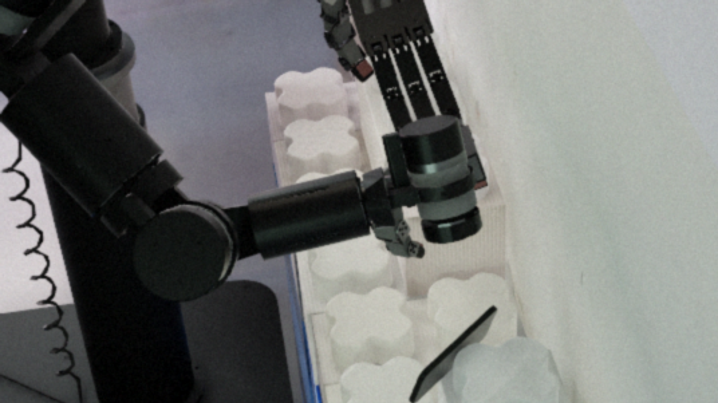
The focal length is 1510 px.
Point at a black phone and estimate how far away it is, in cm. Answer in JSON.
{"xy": [445, 358], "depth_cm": 184.7}
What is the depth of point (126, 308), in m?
2.401
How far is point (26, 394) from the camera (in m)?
2.640
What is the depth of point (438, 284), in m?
2.206
